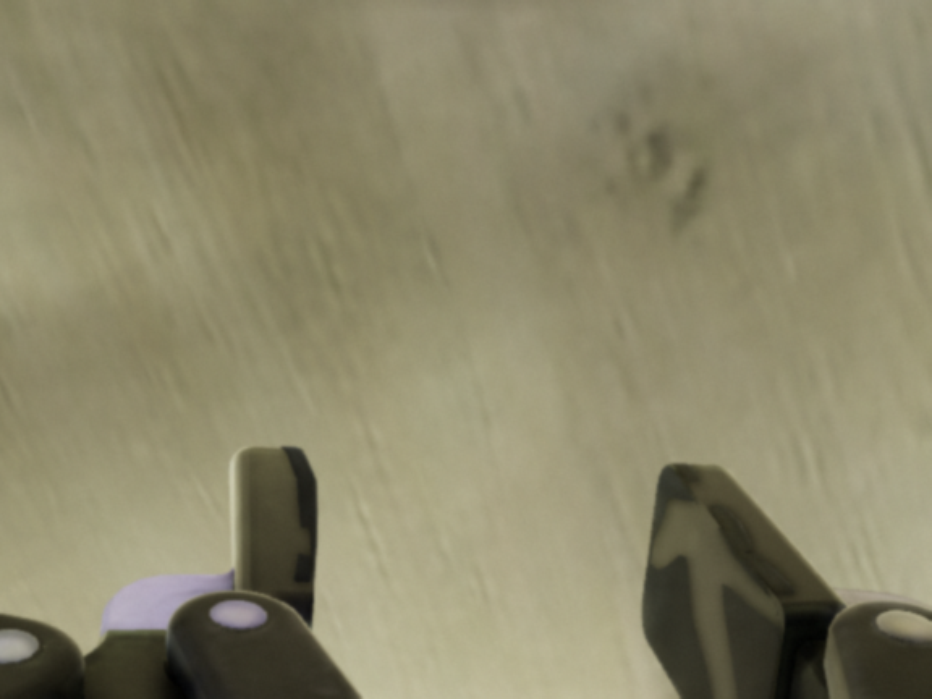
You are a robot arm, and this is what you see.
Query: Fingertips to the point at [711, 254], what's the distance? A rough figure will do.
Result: Roughly 4 in
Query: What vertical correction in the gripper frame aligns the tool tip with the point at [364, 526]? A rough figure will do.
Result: Down by 2 in
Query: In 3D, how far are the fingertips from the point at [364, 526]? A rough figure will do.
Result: Roughly 5 in
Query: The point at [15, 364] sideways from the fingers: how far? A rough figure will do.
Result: Left by 3 in
